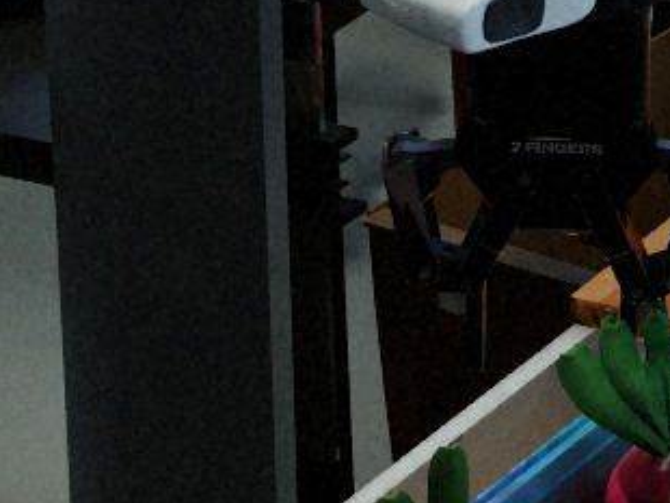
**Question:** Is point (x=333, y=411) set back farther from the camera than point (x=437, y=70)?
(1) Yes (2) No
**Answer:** 2

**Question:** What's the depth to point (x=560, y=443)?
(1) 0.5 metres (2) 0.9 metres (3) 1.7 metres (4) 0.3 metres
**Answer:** 3

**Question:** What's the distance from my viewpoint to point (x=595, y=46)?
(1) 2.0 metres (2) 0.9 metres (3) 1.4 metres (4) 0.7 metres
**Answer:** 1

